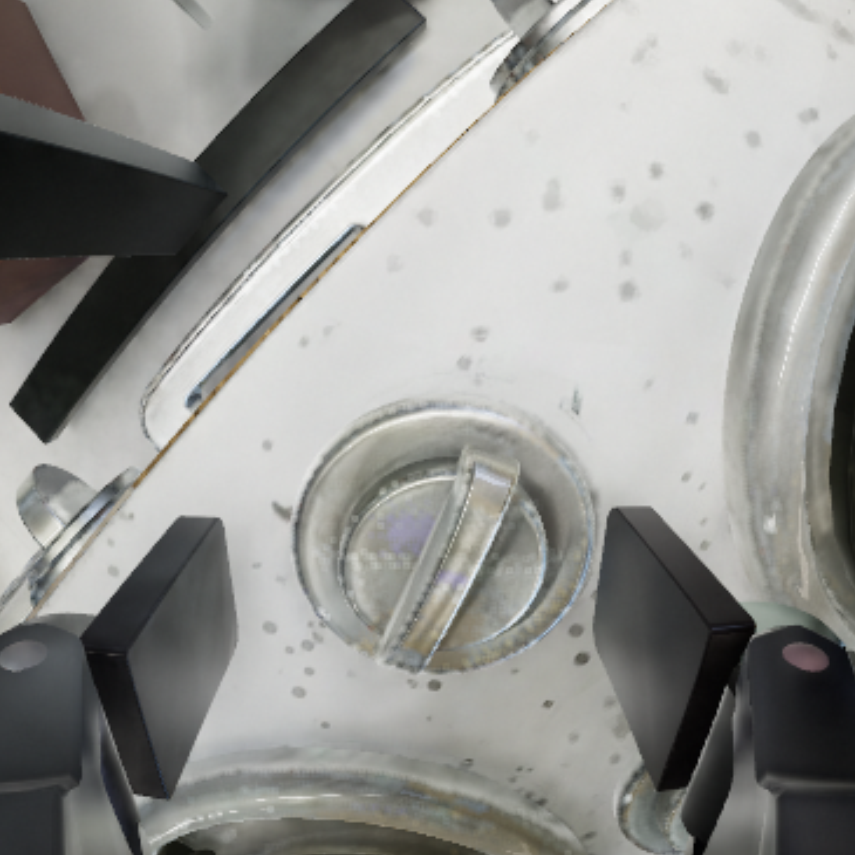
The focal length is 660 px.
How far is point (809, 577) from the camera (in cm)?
10.3
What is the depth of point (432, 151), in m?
0.220
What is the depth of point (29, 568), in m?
0.267
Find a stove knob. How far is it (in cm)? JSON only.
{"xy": [472, 532], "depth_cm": 9.4}
